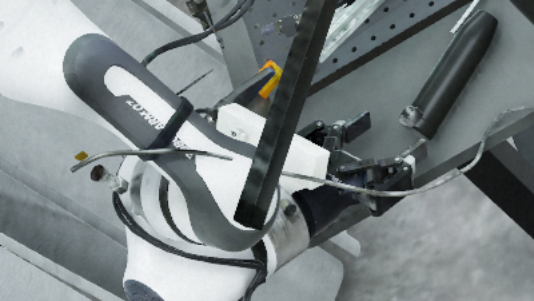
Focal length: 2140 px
Does the black cylinder at (x=461, y=70) fit in 0.08 feet of space side to side? Return a boolean.
False
From this vantage point, how far off is the black cylinder at (x=461, y=70)? Measure in feet. No need to be exact.
7 feet
